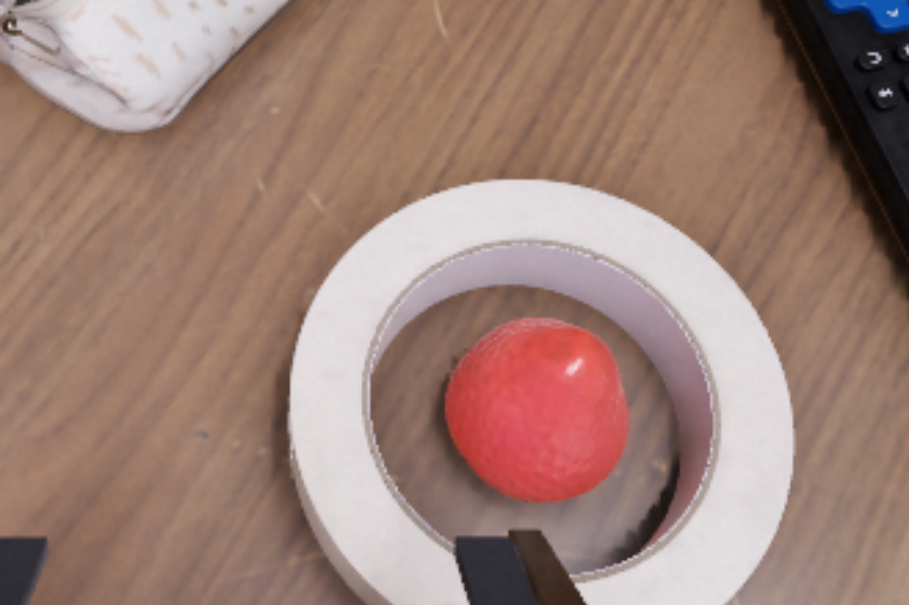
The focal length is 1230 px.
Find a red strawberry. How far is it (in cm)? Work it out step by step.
Pixel: (509, 424)
Edge pixels: (513, 320), (558, 499)
Size in pixels = √((558 − 513)² + (499 − 320)²) = 185 px
True size ≈ 4.2 cm
Distance = focal length × true size ÷ size in pixels = 1230 × 4.2 ÷ 185 = 27.9 cm
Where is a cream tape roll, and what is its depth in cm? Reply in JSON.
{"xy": [694, 316], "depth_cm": 28.7}
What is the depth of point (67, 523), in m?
0.29
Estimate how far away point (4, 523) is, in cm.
29.2
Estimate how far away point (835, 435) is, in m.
0.30
